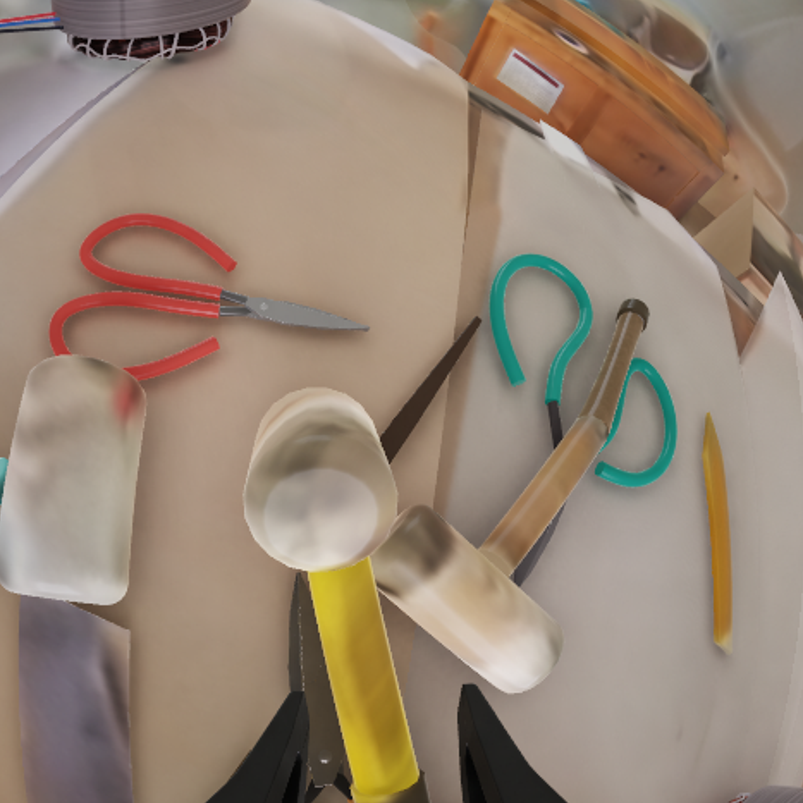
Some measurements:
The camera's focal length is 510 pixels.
Query: On which side, left or right, of the fingers is the wooden handled mallet near x=446, y=566?
Result: right
Query: On which side, left or right, of the fingers is the red handled scissors near x=196, y=238?
Result: left
Query: On which side, left or right, of the fingers is the purple strip?
Result: left
Query: On which side, left or right, of the fingers is the teal handled mallet near x=43, y=501?
Result: left
Query: On which side, left or right, of the fingers is the surface at x=104, y=222?
Result: left
